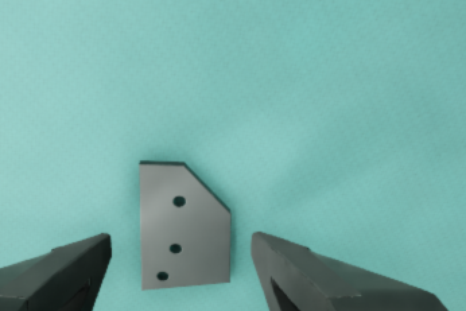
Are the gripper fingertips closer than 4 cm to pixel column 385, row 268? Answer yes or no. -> no
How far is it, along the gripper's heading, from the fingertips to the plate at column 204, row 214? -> Roughly 1.6 cm.
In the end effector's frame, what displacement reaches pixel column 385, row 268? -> 8.9 cm right, then 2.6 cm down, then 1.9 cm forward.
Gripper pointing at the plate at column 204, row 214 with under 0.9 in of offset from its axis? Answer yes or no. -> yes
